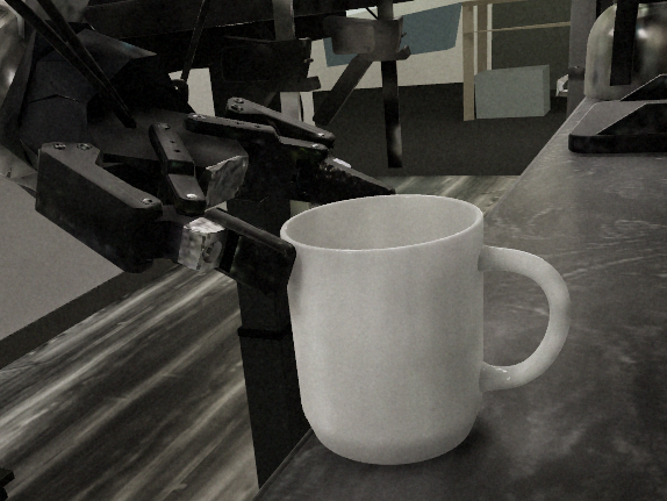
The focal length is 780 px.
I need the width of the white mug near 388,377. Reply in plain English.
The true width of the white mug near 388,377 is 103 mm.
